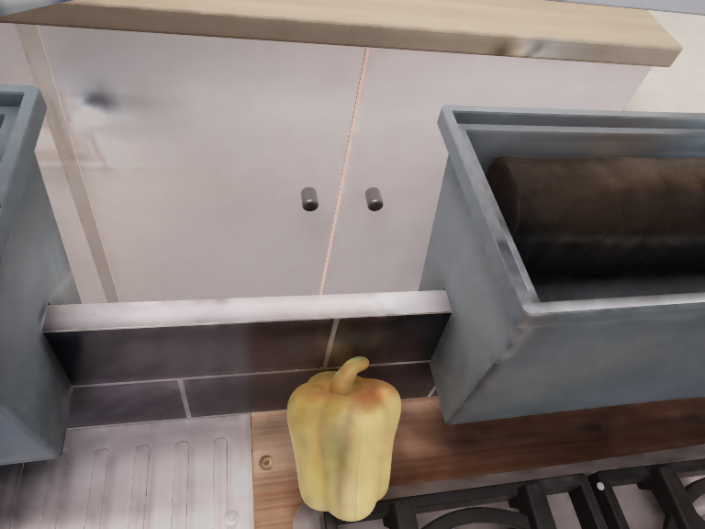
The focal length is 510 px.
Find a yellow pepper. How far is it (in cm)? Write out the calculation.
Pixel: (340, 435)
Edges: (327, 511), (352, 358)
Size in pixels = √((352 − 327)² + (511 − 358)²) = 155 px
Physical size ≈ 6.5 cm
Depth = focal length × physical size ÷ size in pixels = 510 × 6.5 ÷ 155 = 21.4 cm
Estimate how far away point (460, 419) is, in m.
0.230
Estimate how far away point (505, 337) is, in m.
0.166
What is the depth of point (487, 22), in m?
0.450
